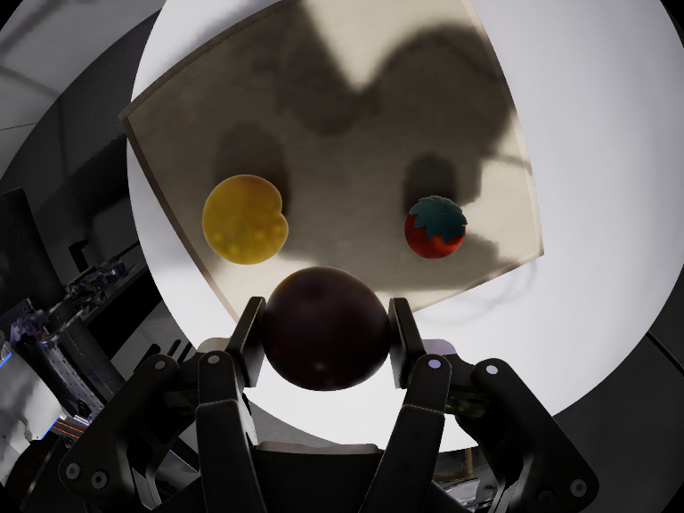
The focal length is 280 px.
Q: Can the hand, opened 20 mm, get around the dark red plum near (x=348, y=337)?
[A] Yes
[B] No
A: B
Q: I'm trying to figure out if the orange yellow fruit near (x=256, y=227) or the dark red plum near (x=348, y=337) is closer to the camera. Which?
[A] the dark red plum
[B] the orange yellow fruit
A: A
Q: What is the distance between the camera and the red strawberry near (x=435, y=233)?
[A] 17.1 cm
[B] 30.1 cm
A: A
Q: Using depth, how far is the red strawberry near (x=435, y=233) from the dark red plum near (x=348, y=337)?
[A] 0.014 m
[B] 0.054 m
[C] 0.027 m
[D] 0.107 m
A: D
